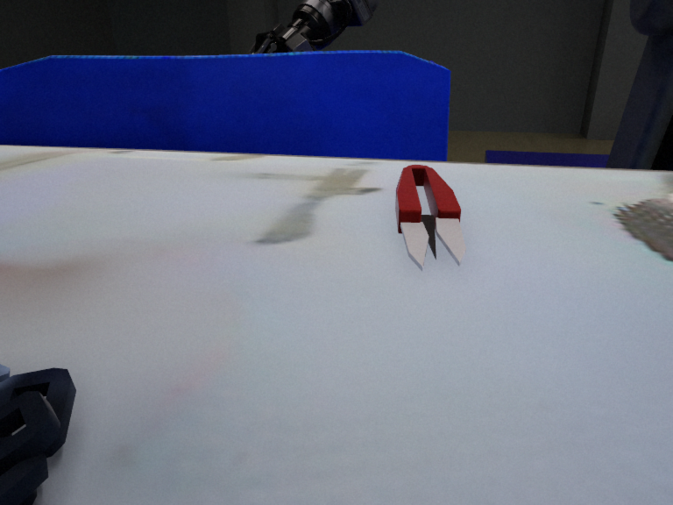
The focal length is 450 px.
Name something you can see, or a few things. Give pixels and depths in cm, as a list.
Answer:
- red handled thread snips (449, 229): 13.8 cm

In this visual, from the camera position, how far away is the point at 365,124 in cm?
39.8

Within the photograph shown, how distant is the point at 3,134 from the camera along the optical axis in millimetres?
374

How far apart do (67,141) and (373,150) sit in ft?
0.844

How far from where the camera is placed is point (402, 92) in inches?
15.72

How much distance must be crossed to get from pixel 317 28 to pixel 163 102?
0.424 meters

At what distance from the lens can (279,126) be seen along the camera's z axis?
0.377m

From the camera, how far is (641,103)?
549 millimetres

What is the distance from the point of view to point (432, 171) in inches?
7.75

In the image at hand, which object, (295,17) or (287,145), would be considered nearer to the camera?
(287,145)

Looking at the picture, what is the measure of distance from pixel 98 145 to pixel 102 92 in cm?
4.3

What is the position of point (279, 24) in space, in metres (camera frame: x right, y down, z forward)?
(-0.087, -0.345, 0.687)

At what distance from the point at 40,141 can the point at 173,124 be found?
11.5cm

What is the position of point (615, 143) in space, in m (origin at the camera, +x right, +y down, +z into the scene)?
(0.391, -0.153, 0.635)

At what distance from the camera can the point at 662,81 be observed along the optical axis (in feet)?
1.627

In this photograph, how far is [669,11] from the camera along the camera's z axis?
1.490ft

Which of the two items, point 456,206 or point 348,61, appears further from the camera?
point 348,61
